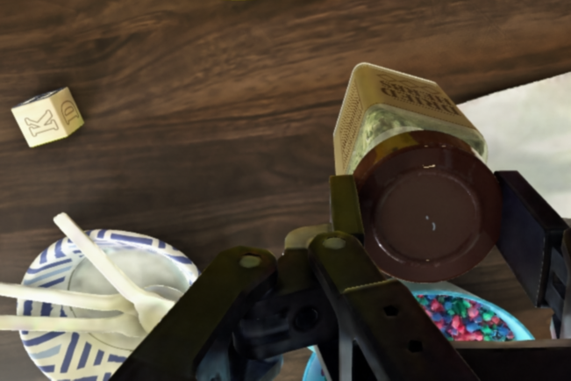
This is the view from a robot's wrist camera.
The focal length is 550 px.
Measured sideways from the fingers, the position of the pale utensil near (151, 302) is 15cm left.
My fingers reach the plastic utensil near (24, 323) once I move 24cm left, 19cm down and 18cm forward.
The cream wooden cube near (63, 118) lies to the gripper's left.
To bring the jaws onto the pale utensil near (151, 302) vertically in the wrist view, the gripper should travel 19cm down.
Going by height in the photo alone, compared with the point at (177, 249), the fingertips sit higher.
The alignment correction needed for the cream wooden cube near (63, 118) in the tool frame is 20cm left and 4cm down.
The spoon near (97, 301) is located 33cm from the end effector's fingertips.
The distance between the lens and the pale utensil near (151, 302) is 42cm.
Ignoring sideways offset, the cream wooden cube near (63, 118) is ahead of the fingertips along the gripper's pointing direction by 20cm.
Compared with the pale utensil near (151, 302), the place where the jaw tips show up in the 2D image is higher.
